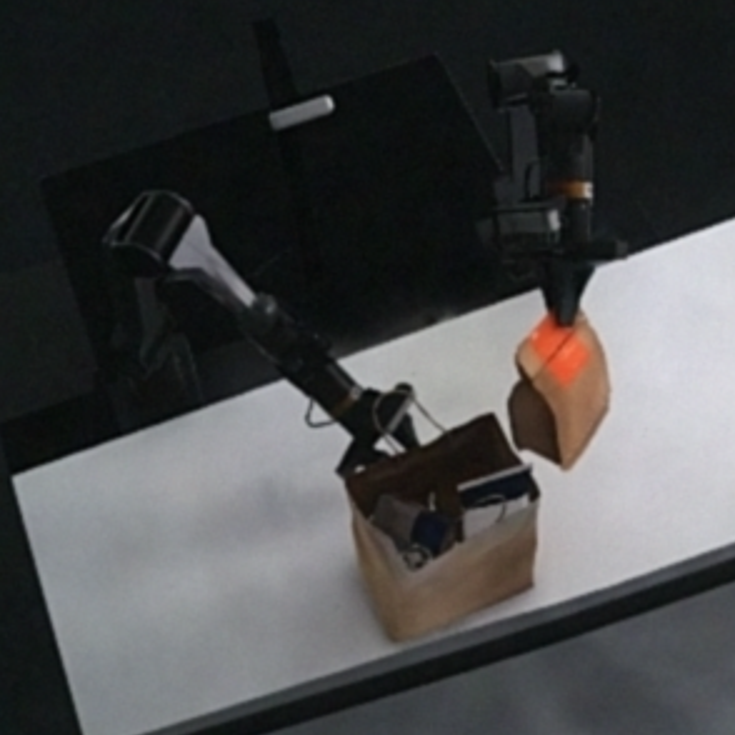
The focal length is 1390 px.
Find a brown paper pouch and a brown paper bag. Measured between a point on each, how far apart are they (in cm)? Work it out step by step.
Brown paper pouch: at (568, 406), depth ~ 154.4 cm
Brown paper bag: at (458, 583), depth ~ 171.6 cm
Difference across the image ~ 25.1 cm
Depth difference = 171.6 - 154.4 = 17.2 cm
Straight-line distance = sqrt(difference across the image**2 + depth difference**2) = sqrt(25.1**2 + 17.2**2) = 30.4 cm
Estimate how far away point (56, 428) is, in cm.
205.0
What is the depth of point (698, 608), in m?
1.024
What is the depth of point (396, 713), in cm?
100.6
